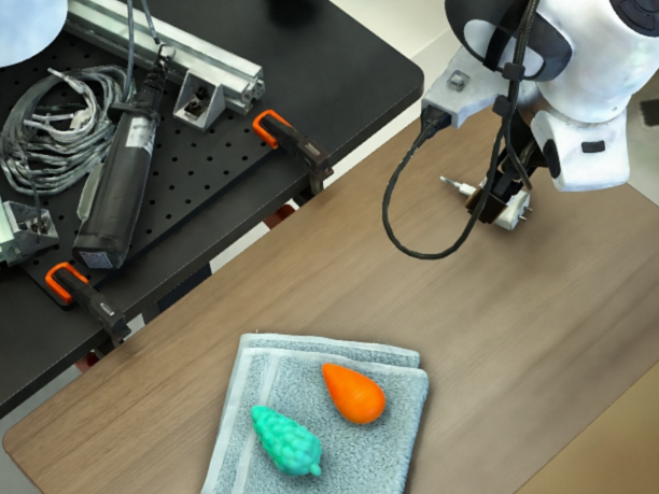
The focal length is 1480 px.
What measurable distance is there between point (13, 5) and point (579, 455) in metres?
0.716

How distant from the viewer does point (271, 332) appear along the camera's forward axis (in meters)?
1.401

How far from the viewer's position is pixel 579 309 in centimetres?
140.0

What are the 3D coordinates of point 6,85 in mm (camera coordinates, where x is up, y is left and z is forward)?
(172, 343, 1572)

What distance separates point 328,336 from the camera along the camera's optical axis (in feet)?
4.578

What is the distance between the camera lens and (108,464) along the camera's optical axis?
133.0 cm

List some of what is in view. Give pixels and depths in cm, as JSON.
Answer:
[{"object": "orange toy carrot", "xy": [356, 409], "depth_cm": 130.5}, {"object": "teal toy grapes", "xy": [293, 459], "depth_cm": 126.9}]

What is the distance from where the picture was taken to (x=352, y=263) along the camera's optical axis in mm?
1441

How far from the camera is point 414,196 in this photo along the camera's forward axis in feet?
4.866

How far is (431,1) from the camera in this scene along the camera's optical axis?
8.522ft

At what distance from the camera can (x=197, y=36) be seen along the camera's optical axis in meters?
1.613

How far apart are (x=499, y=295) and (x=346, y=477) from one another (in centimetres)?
24.5

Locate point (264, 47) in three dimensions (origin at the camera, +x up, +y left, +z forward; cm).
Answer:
(21.6, 7.1, 159.9)

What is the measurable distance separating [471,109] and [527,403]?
10.96 inches

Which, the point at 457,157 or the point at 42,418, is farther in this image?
the point at 457,157

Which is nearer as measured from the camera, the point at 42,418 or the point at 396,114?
the point at 42,418

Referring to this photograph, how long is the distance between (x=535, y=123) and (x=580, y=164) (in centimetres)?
5.3
